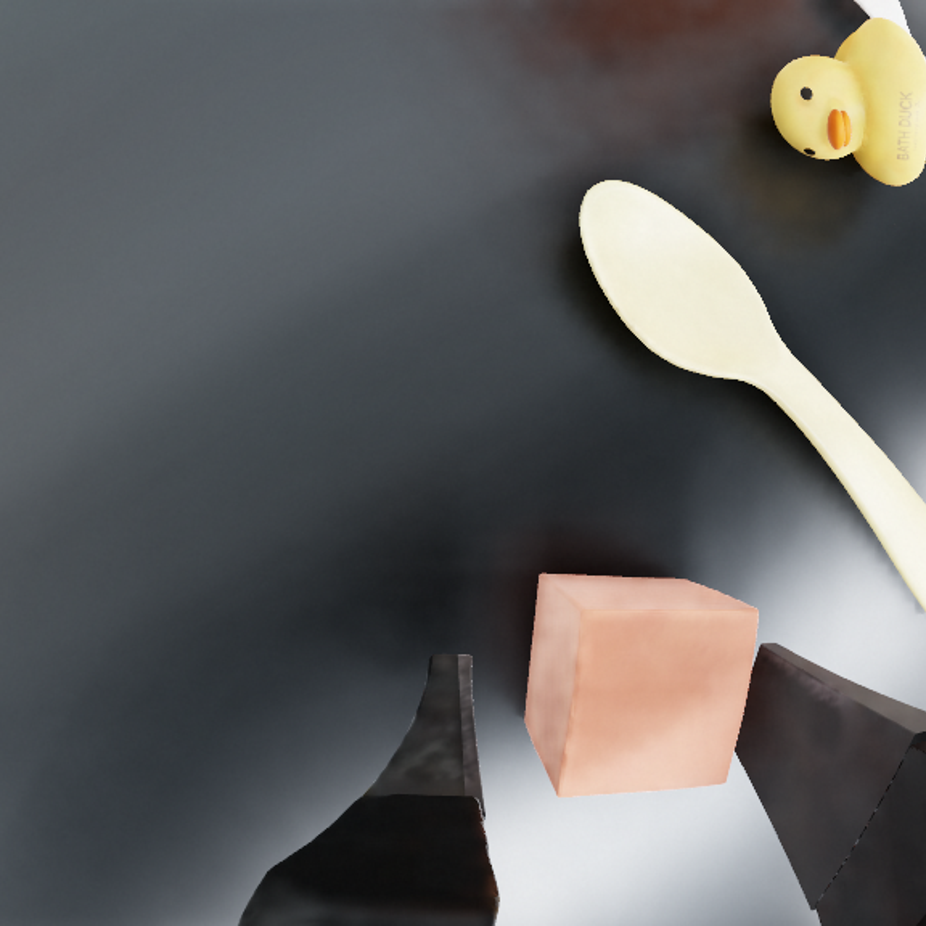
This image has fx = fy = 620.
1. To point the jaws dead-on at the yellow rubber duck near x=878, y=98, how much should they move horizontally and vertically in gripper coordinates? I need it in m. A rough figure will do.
Right: 0.07 meters; up: 0.13 meters
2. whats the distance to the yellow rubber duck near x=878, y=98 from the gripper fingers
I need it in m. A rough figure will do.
0.15 meters
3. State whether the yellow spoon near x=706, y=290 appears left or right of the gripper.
Right
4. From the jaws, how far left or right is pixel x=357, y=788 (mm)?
Left: 51 millimeters
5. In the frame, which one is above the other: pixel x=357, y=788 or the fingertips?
The fingertips
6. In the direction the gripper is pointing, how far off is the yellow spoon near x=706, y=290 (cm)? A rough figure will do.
4 centimeters
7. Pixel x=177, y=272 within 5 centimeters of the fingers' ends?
No
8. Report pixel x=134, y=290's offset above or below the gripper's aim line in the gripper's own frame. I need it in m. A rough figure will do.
Up: 0.08 meters
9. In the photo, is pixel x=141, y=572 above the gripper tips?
Yes
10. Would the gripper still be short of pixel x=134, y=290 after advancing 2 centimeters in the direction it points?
Yes
